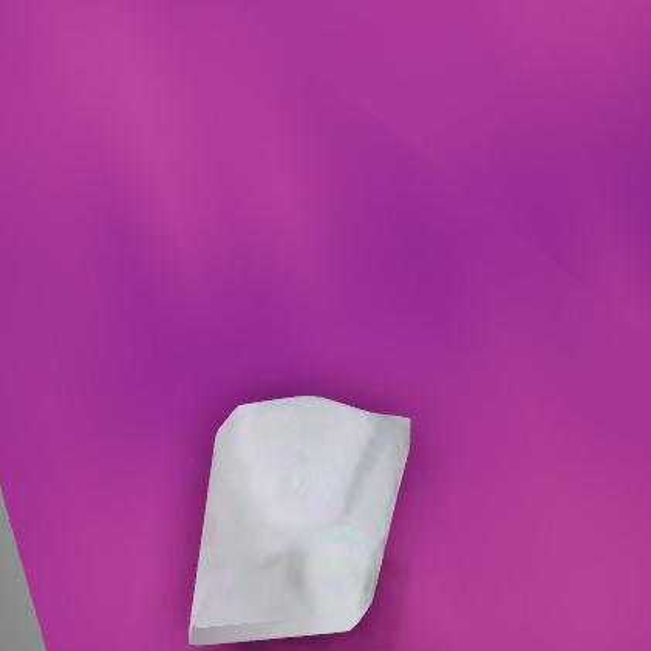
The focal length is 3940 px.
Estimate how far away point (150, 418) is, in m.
0.721
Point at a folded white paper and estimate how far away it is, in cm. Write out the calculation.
Position in the image: (294, 524)
Endpoints: (285, 637), (318, 397)
Span in the image = √((318 - 285)² + (637 - 397)²) = 242 px
Actual span ≈ 4.3 cm
Distance = focal length · actual span / span in the image = 3940 · 4.3 / 242 = 70.0 cm
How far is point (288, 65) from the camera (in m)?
0.740
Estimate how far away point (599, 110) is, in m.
0.737
